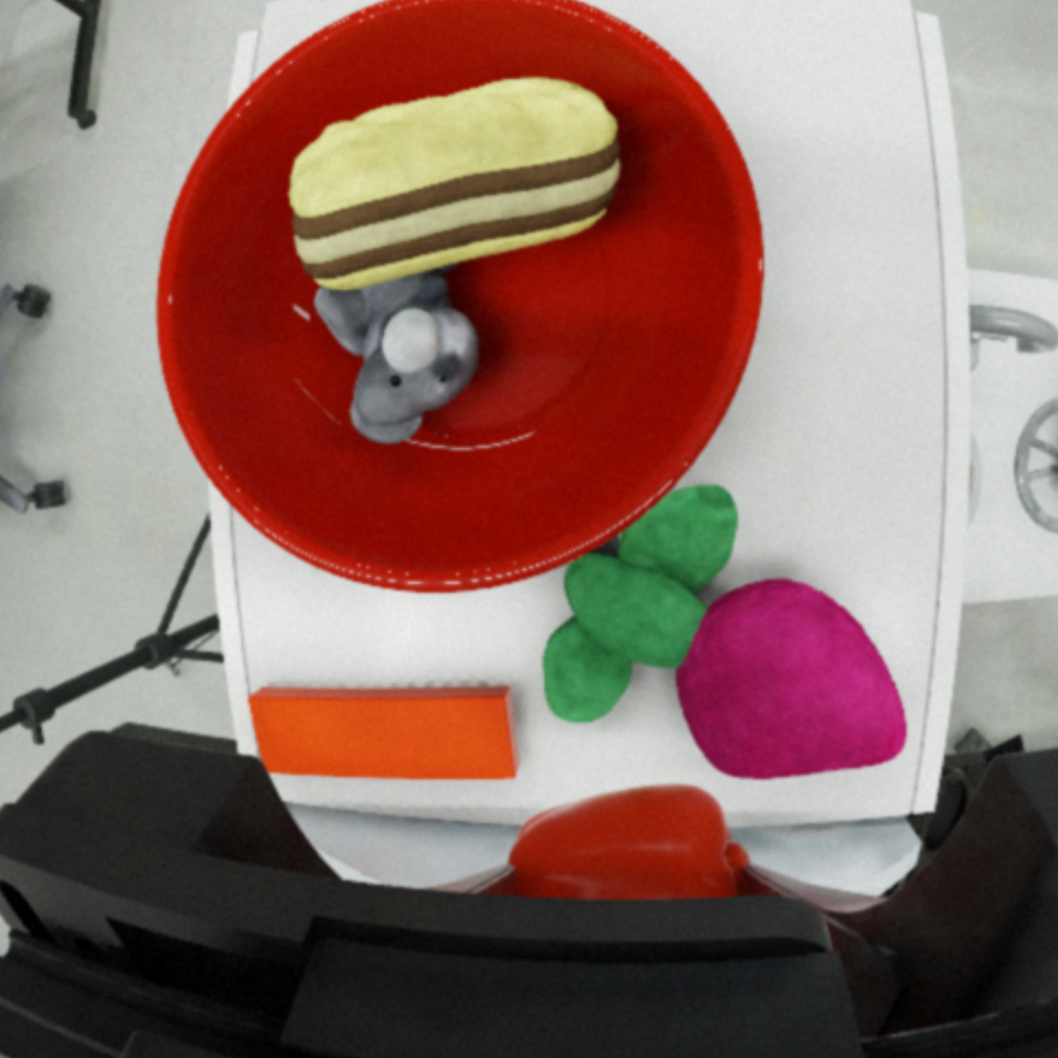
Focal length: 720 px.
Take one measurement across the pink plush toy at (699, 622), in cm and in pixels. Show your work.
Physical span: about 10.3 cm
Opposite edges: (564, 576), (897, 689)
Span in the image = sqrt((897 - 564)^2 + (689 - 576)^2) = 352 px
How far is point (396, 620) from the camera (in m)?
0.223
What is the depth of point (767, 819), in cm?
22.8
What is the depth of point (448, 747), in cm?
21.5
